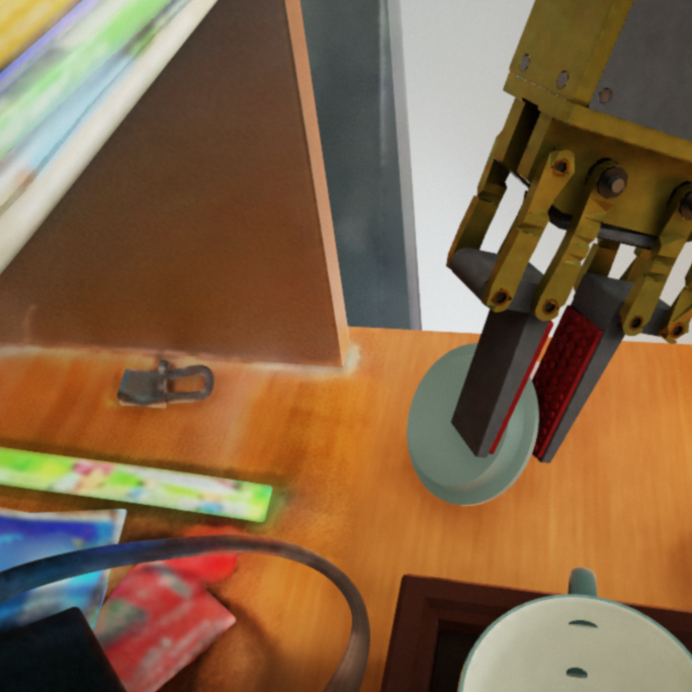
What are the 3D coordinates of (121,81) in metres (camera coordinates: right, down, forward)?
(-0.050, -0.060, 0.190)

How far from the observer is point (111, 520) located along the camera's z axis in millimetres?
366

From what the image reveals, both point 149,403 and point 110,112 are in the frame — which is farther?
point 149,403

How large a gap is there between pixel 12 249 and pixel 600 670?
194mm

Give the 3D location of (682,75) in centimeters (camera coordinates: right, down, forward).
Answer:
(9.9, -8.0, 24.6)

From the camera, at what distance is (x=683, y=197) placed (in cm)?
27.3

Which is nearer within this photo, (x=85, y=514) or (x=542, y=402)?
(x=542, y=402)

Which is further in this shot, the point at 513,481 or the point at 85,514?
the point at 85,514

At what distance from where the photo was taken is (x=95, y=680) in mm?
282

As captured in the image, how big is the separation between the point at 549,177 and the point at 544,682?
0.149 metres

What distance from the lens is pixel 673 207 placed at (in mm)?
276

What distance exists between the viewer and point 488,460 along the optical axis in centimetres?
31.9

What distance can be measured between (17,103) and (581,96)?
0.155 m

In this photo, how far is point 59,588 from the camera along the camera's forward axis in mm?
341

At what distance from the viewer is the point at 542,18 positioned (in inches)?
10.13

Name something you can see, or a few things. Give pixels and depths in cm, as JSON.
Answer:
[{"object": "dark curved band", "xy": [146, 551], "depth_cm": 30.5}, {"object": "dark grey clip", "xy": [155, 388], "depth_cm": 42.2}, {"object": "green ruler", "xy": [167, 495], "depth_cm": 37.9}]

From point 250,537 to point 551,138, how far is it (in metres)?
0.176

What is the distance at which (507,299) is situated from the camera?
0.272 m
